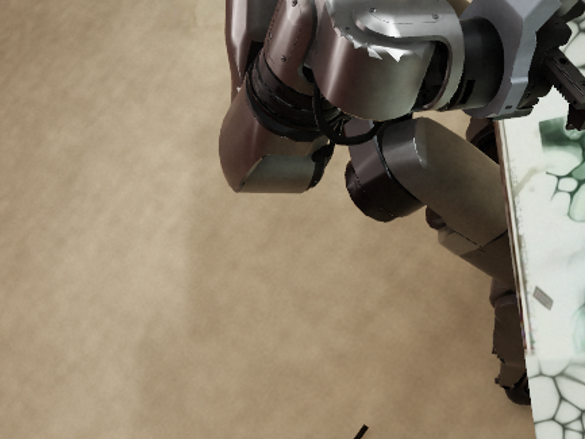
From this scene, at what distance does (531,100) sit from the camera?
45.8 cm

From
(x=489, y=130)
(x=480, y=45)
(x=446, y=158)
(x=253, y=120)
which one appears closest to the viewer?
(x=480, y=45)

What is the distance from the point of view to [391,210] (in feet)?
2.770

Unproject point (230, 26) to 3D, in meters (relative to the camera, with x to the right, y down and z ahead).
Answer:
(-0.042, -0.130, 0.534)

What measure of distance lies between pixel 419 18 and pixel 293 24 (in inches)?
2.77

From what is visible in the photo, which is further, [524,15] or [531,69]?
[531,69]

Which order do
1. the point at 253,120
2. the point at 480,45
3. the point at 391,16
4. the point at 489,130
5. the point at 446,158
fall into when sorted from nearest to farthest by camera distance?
the point at 391,16 < the point at 480,45 < the point at 253,120 < the point at 446,158 < the point at 489,130

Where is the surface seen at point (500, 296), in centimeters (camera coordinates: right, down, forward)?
(28.4, 10.5, 101.4)

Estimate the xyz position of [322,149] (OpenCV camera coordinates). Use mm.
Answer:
(20, -45, 505)

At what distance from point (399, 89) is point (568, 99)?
0.318 feet

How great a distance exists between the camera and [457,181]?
0.811 meters

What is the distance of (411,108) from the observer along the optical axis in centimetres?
43.3

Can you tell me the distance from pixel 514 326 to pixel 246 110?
0.677m

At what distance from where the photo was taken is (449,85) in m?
0.412

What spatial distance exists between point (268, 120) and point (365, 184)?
1.216 feet

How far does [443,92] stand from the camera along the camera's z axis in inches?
16.31

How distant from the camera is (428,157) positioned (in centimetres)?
80.2

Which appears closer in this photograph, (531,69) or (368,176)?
(531,69)

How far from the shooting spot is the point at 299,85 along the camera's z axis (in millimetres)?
452

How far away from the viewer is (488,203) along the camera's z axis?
830 mm

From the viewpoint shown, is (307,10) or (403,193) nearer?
(307,10)

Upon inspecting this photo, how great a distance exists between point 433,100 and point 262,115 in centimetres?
11.1

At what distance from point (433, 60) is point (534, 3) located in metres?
0.064
